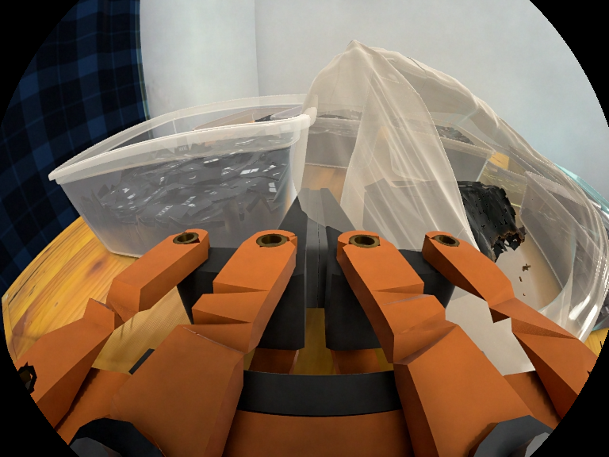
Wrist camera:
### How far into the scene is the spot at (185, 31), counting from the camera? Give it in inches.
9.0

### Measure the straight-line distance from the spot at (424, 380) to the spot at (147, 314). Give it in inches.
4.8

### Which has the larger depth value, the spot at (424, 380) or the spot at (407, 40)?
spot at (407, 40)

